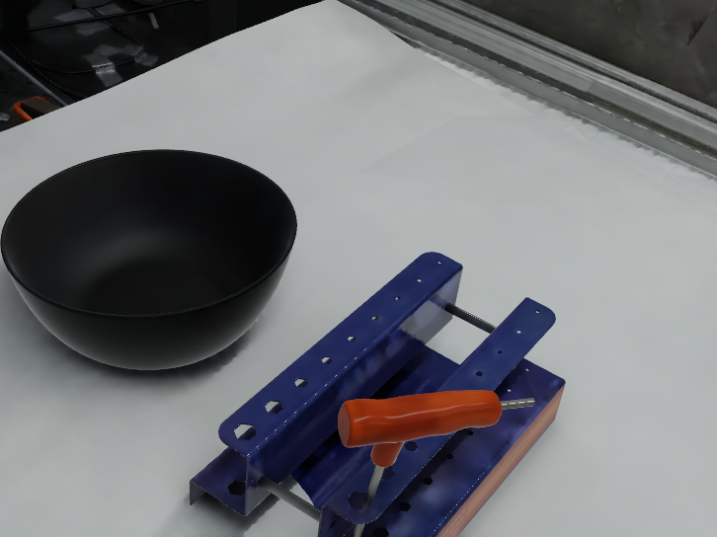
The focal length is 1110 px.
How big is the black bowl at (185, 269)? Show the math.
True span ~ 16.5 cm
Opposite edges: (3, 259), (289, 259)
Span in the image = 289 - 3 = 286 px
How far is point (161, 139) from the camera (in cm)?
83.6
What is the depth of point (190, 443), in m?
0.616
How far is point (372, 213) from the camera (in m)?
0.818
